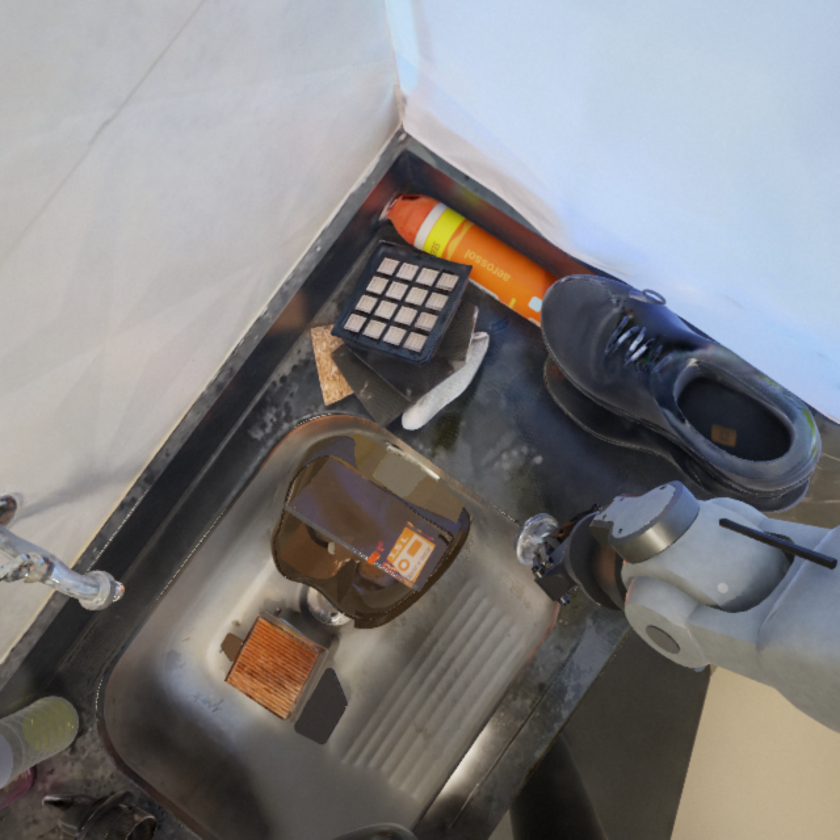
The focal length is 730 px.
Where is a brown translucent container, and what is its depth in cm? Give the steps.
Position in the image: (397, 495)
Opposite edges: (291, 476), (437, 580)
Size in the image = sqrt((437 - 291)^2 + (580 - 476)^2) = 179 px
Actual size ≈ 24.3 cm
Depth = focal length * actual size / size in the image = 730 * 24.3 / 179 = 99.1 cm
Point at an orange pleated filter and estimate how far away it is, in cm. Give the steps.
Position in the image: (273, 656)
Opposite edges: (244, 639), (344, 709)
Size in the image = sqrt((344 - 244)^2 + (709 - 639)^2) = 122 px
Actual size ≈ 16.8 cm
Depth = focal length * actual size / size in the image = 730 * 16.8 / 122 = 100.5 cm
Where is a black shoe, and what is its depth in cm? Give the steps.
Position in the image: (579, 318)
Opposite edges: (546, 291), (810, 476)
Size in the image = sqrt((810 - 546)^2 + (476 - 291)^2) = 322 px
Actual size ≈ 28.3 cm
Depth = focal length * actual size / size in the image = 730 * 28.3 / 322 = 64.2 cm
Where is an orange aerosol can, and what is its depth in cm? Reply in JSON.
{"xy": [523, 290], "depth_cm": 79.0}
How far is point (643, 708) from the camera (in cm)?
139.3
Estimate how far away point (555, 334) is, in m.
0.707
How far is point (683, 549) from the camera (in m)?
0.416
